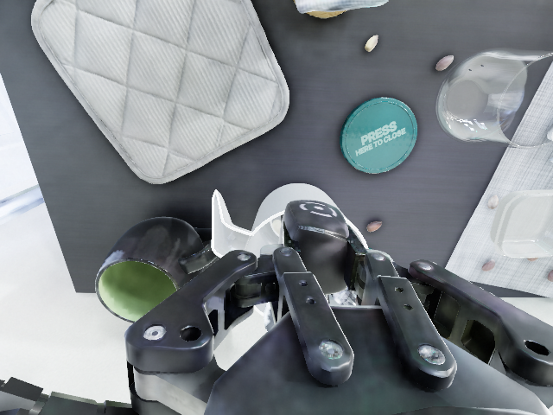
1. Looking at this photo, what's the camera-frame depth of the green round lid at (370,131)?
The green round lid at (370,131) is at a depth of 33.0 centimetres.
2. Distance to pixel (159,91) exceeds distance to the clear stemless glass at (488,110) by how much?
Pixel (159,91) is more remote from the camera than the clear stemless glass at (488,110) by 6.9 centimetres.
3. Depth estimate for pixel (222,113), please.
The camera depth at pixel (222,113) is 31.1 centimetres.
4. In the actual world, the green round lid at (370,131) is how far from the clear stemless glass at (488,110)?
As the crow flies, the green round lid at (370,131) to the clear stemless glass at (488,110) is 11.7 centimetres.
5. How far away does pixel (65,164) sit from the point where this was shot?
The camera's distance to pixel (65,164) comes out to 35.3 centimetres.
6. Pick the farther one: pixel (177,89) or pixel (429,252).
Depth comparison of pixel (177,89) and pixel (429,252): the farther is pixel (429,252).
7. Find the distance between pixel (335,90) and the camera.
The camera's distance to pixel (335,90) comes out to 31.8 centimetres.
